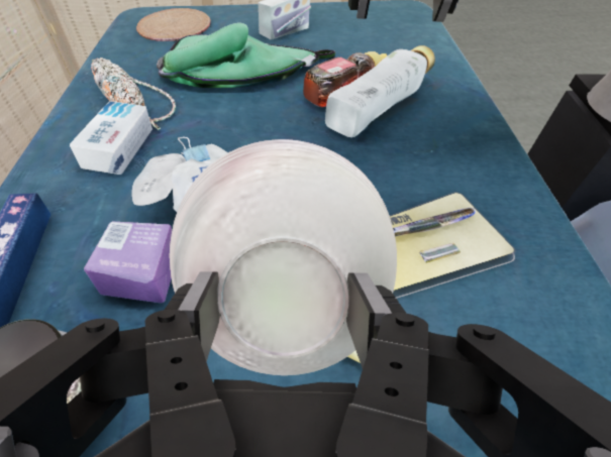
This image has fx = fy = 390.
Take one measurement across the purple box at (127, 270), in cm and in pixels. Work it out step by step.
Actual size: about 7.8 cm
Edges: (126, 298), (130, 222)
Size in pixels = sqrt((130 - 126)^2 + (298 - 222)^2) = 76 px
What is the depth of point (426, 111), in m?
0.593
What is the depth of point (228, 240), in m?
0.154
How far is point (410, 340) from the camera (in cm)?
9.8
